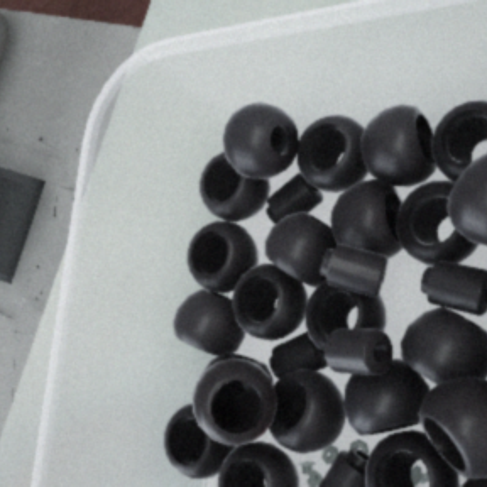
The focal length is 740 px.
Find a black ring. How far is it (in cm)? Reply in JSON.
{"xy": [205, 317], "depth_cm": 17.2}
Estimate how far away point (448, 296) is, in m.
0.143
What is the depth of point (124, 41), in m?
0.802
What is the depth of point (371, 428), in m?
0.145
